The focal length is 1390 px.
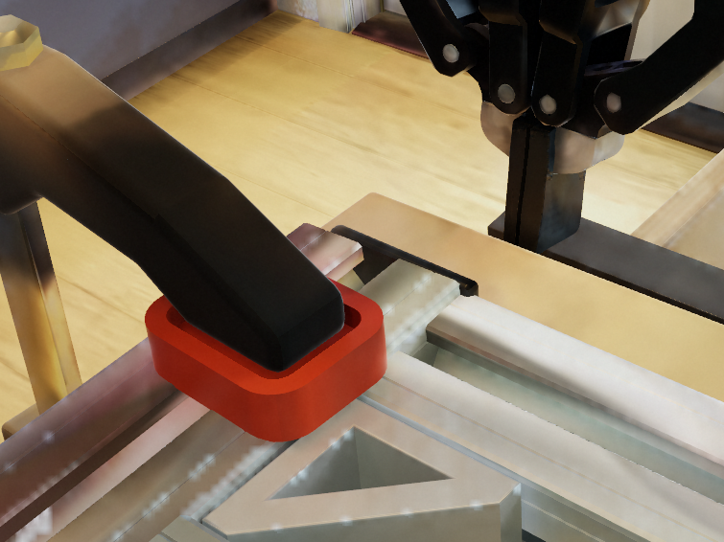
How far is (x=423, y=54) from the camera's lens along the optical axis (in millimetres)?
1983

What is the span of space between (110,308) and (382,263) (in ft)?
4.366

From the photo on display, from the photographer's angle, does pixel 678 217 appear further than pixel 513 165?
Yes

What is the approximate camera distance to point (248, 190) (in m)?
1.757

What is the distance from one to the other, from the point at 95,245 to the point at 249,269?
1.478 m

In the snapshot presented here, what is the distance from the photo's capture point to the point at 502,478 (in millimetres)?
236

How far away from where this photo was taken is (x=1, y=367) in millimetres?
1525

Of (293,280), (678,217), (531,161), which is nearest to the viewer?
(293,280)

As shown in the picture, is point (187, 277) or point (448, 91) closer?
point (187, 277)

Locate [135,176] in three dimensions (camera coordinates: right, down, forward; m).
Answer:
(-0.041, -0.017, 0.255)

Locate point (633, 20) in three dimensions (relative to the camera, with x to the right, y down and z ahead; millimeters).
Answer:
(68, -63, 346)

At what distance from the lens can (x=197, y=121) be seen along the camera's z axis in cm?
190.8

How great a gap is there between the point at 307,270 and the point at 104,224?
42 mm

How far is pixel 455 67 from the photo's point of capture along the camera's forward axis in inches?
14.15

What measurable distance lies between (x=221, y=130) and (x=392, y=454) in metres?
1.662

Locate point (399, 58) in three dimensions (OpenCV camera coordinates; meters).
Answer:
(0.054, -0.306, 1.992)

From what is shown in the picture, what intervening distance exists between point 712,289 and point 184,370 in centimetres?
18.2

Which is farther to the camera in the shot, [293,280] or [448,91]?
[448,91]

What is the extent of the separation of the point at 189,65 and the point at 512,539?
6.084 ft

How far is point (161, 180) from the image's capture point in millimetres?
255

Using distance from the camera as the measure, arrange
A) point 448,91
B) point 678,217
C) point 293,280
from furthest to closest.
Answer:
point 448,91, point 678,217, point 293,280

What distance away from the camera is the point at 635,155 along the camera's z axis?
173.0 centimetres

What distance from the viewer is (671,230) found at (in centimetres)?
44.5
